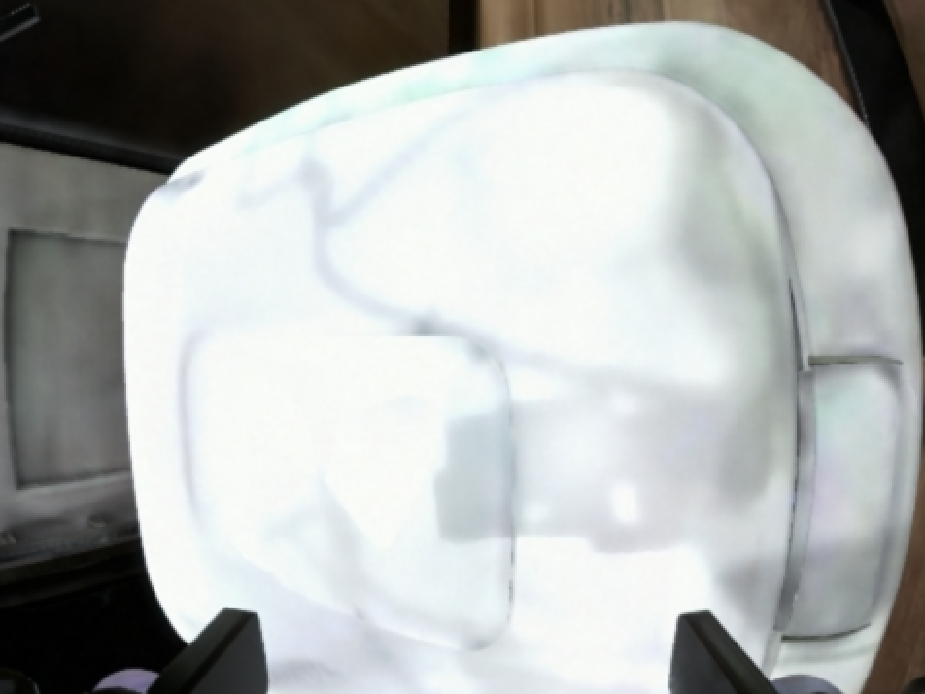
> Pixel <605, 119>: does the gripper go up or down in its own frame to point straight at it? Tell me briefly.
Move the gripper up.
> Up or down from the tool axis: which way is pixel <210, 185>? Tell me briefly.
It's up.
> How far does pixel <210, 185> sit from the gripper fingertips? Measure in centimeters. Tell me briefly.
Pixel <210, 185> sits 21.0 centimeters from the gripper's fingertips.
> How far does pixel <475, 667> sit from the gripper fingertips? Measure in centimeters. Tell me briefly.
Pixel <475, 667> sits 6.6 centimeters from the gripper's fingertips.
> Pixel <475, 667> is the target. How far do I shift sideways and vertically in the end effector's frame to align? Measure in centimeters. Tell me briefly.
Move 0.2 centimeters to the right and 4.4 centimeters down.
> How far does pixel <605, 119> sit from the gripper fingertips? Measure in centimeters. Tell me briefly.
Pixel <605, 119> sits 13.6 centimeters from the gripper's fingertips.
